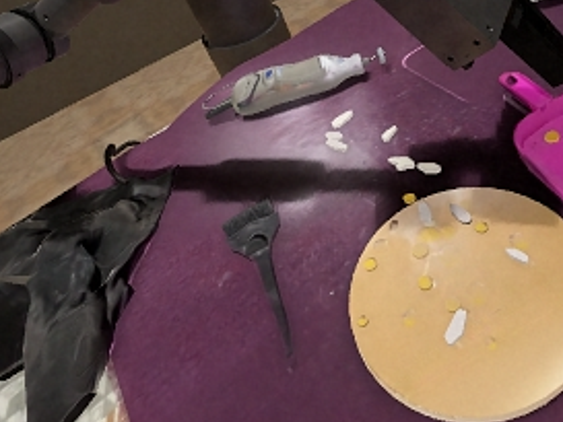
90 cm — is the crumpled black cloth @ column 60, row 361 closer than that to the camera? True or false? true
In the actual world, the round yellow-orange disc @ column 541, row 353 is how far from the spot at column 349, row 114? about 36.3 cm
Measured from the camera, is the round yellow-orange disc @ column 541, row 353 farther than the spot at column 545, row 106? True or false? false
Tell me the distance from the camera to the spot at column 403, row 270. about 46.8 cm
Compute the depth of the spot at column 38, row 412 in camera coordinates. about 52.6 cm
